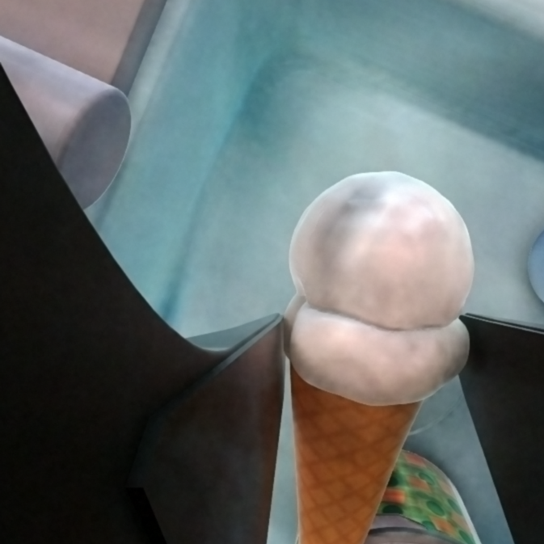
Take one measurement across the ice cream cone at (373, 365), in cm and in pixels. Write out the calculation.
Actual size: about 7.8 cm
Edge pixels: (363, 543), (386, 171)
Size in the image = sqrt((386 - 363)^2 + (543 - 171)^2) = 373 px
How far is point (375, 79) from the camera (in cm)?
18.1
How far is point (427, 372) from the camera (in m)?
0.10
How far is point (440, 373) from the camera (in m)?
0.10
